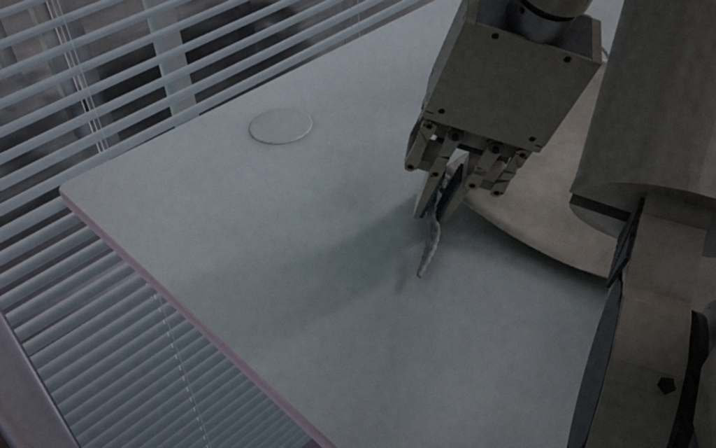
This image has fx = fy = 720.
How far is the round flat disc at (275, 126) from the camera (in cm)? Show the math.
Physical size ≈ 6.2 cm
Edges: (248, 126), (311, 126)
Apparent size = 311 - 248 = 63 px
Distance = focal length · physical size / apparent size = 720 · 6.2 / 63 = 70.9 cm
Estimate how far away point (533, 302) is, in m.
0.517
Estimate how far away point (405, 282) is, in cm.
53.8
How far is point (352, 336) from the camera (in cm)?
50.2
